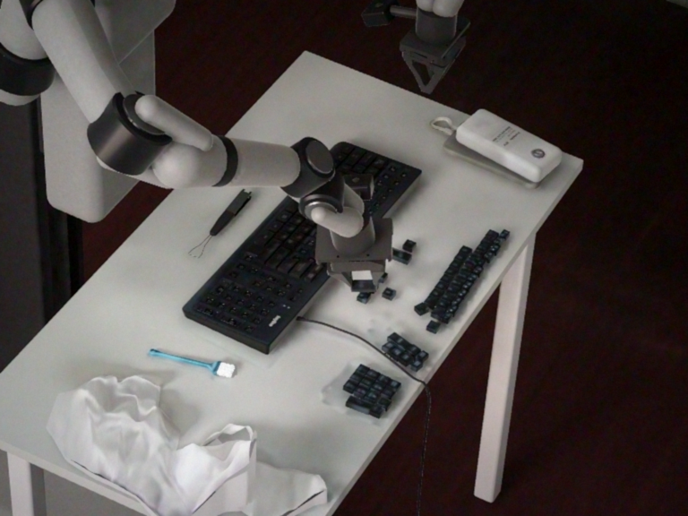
The vector from the gray slab at (x=465, y=152) to the black keyboard at (x=251, y=307) has a length of 0.46 meters.
Of the pair the crumpled white sheet at (x=225, y=468) and the gray slab at (x=465, y=152), the one farther out is the gray slab.
The camera is separated from the white cloth at (x=133, y=439) by 2.96 meters.
Measured from the camera, the black keyboard at (x=251, y=307) is 3.14 meters away.
The depth of the white power bank at (x=498, y=131) is 3.39 meters.
